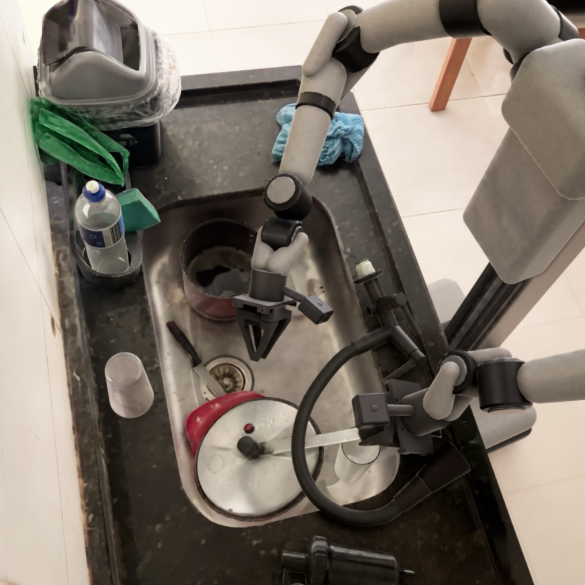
What's the camera depth reading for the black faucet near column 378, row 299? Round it.
Answer: Approx. 111 centimetres.
What's the camera depth reading for the drinking cup near column 122, row 378? Round it.
Answer: Approx. 93 centimetres.
What's the camera depth reading for the green plastic bag near column 71, row 137? Round it.
Answer: Approx. 107 centimetres.
